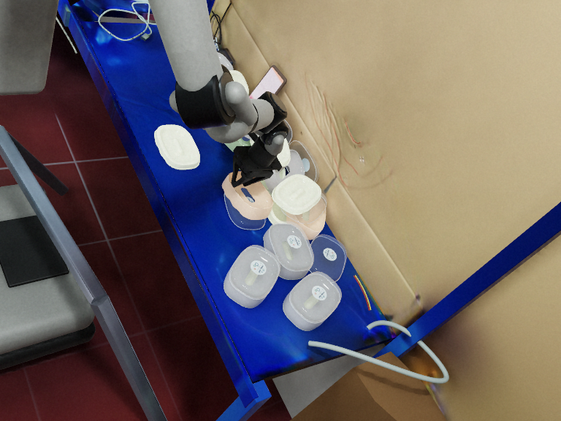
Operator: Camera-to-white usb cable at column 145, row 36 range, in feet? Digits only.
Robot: 5.3
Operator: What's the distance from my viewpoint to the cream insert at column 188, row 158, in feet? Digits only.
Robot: 4.5
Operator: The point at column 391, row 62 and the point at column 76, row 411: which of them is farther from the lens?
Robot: point at column 76, row 411
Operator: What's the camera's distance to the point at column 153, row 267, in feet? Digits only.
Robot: 6.0
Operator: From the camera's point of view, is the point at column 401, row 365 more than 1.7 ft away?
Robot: yes
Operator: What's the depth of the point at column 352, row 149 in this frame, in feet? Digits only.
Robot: 4.4
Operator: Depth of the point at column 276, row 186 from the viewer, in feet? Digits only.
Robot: 4.5
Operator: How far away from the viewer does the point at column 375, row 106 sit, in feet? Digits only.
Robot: 4.1
